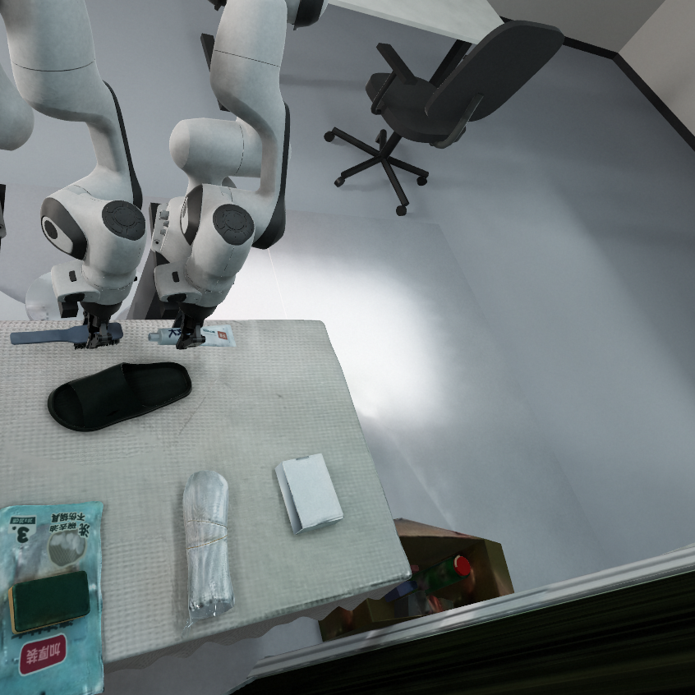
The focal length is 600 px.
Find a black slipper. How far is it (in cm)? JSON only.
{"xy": [67, 404], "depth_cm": 112.0}
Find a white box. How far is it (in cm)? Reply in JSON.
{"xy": [310, 509], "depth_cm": 113.7}
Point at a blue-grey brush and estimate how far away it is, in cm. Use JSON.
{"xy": [36, 337], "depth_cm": 109.2}
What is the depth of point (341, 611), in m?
1.651
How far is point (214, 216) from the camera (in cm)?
92.1
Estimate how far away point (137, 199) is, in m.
1.023
